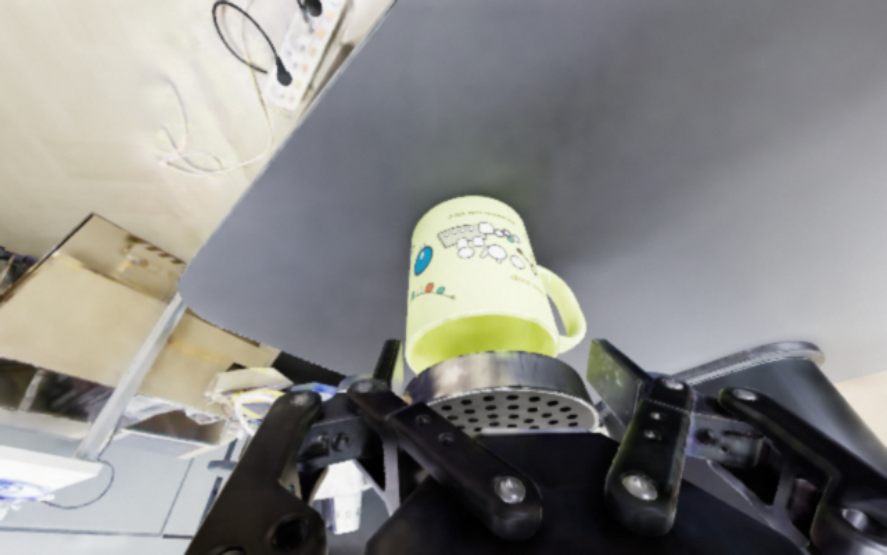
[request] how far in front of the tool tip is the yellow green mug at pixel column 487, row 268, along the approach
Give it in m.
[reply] 0.018
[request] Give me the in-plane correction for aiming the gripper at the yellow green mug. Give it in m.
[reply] 0.000 to the left, 0.035 up
